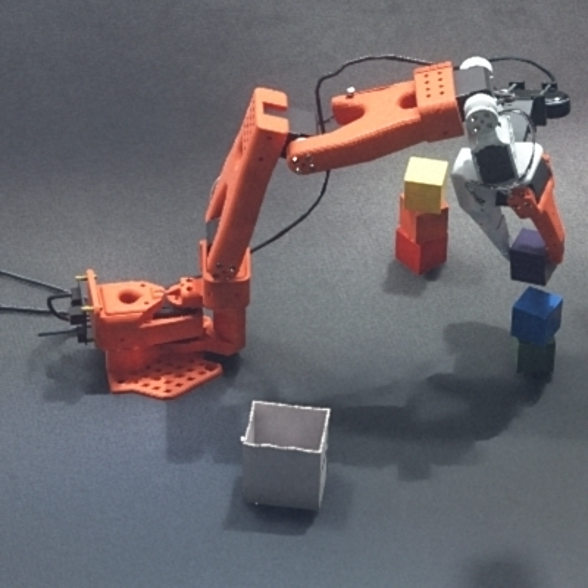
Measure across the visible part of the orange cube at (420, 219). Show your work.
Actual size ~ 3.9 cm
Endpoints: (399, 218), (448, 221)
Apparent size = sqrt((448 - 399)**2 + (221 - 218)**2) = 49 px
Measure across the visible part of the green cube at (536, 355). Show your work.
Actual size ~ 3.2 cm
Endpoints: (513, 355), (555, 355)
Apparent size = 555 - 513 = 42 px
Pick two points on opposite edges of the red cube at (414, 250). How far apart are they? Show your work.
Actual size ~ 4.1 cm
Endpoints: (395, 248), (446, 255)
Apparent size = sqrt((446 - 395)**2 + (255 - 248)**2) = 51 px
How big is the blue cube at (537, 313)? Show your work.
Actual size ~ 3.9 cm
Endpoints: (527, 340), (545, 292)
Apparent size = sqrt((545 - 527)**2 + (340 - 292)**2) = 51 px
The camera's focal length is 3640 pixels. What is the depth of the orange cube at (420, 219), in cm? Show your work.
Depth = focal length * actual size / apparent size = 3640 * 3.9 / 49 = 289.7 cm
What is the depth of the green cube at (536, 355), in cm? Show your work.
Depth = focal length * actual size / apparent size = 3640 * 3.2 / 42 = 277.3 cm
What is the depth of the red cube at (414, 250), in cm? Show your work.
Depth = focal length * actual size / apparent size = 3640 * 4.1 / 51 = 292.6 cm
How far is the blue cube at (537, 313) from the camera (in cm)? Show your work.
Depth = focal length * actual size / apparent size = 3640 * 3.9 / 51 = 278.4 cm
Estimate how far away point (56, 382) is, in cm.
277.6
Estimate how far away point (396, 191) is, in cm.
297.6
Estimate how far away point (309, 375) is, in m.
2.80
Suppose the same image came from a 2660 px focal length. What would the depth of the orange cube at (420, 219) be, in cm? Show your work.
Depth = focal length * actual size / apparent size = 2660 * 3.9 / 49 = 211.7 cm
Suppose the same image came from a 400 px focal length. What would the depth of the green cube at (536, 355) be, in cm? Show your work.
Depth = focal length * actual size / apparent size = 400 * 3.2 / 42 = 30.5 cm
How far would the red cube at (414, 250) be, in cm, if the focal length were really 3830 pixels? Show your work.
Depth = focal length * actual size / apparent size = 3830 * 4.1 / 51 = 307.9 cm
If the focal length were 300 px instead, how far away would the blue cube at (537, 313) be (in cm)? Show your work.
Depth = focal length * actual size / apparent size = 300 * 3.9 / 51 = 22.9 cm
